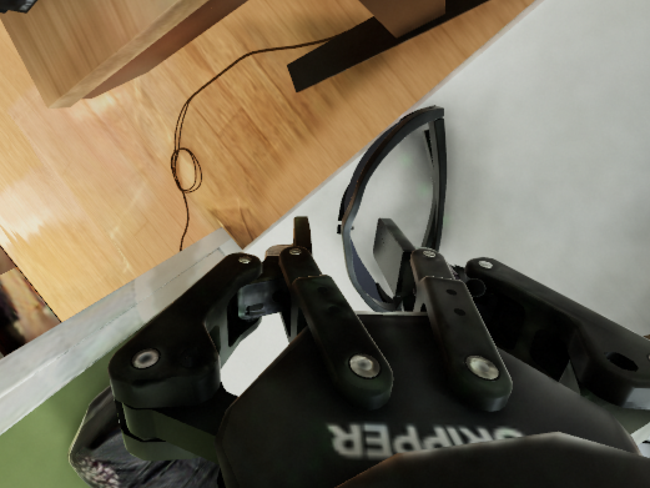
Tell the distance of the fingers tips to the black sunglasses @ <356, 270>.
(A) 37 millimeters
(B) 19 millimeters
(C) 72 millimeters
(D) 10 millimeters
C
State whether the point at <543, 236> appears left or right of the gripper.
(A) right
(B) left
A
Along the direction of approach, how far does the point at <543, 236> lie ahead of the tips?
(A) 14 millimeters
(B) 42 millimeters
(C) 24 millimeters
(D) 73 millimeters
A
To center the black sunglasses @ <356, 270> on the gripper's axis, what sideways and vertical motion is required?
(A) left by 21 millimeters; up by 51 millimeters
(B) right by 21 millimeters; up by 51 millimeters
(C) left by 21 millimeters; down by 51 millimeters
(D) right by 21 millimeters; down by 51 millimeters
D
